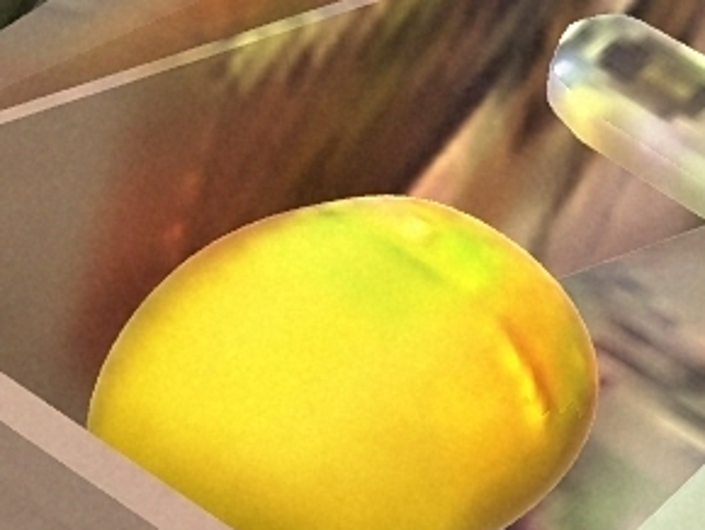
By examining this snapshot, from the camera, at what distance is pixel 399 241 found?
668mm

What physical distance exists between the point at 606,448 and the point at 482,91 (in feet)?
0.196

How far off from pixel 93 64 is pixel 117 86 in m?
0.010

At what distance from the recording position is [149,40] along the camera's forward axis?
0.669 metres

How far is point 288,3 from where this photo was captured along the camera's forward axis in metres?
0.677

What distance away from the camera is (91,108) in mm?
656

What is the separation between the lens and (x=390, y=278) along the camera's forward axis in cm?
66.2

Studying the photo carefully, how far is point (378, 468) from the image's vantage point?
0.650 metres

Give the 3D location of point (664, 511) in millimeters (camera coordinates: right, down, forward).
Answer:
(43, 34, 627)

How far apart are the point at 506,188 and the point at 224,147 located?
6.1 cm

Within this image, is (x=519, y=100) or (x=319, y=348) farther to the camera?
(x=519, y=100)

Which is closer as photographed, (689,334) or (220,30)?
(220,30)

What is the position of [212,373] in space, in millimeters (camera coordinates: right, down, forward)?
(-20, 16, 652)

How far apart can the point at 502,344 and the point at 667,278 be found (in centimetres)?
8.0

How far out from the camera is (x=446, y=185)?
712mm

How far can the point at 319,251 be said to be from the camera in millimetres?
665

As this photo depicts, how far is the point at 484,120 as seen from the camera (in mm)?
705

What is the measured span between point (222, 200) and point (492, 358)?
5.3 centimetres

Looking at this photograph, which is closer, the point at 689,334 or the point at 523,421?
the point at 523,421

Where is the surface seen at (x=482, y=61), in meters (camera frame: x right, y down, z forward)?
(0.020, -0.031, 0.695)

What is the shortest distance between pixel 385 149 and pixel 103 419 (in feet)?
0.226
